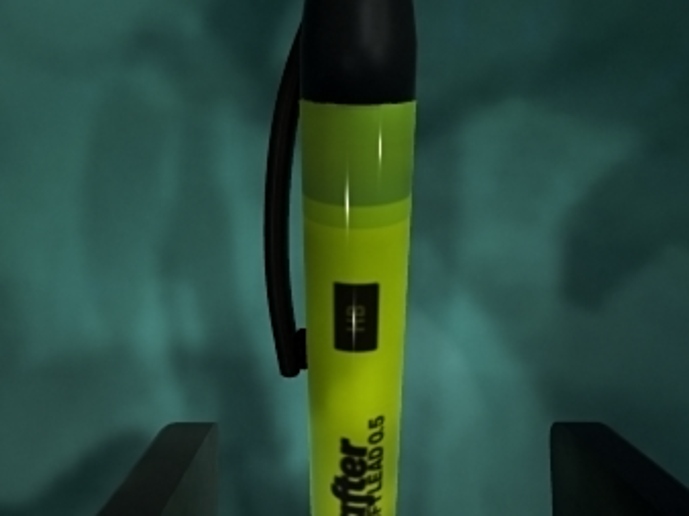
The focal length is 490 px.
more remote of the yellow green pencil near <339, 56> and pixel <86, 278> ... pixel <86, 278>
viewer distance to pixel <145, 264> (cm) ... 10.4
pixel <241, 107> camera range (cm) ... 9.1
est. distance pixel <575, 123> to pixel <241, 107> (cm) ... 6.1
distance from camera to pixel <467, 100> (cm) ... 8.8
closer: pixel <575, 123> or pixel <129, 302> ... pixel <575, 123>
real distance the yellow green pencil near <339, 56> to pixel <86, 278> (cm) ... 7.9
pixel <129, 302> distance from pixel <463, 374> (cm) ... 7.4
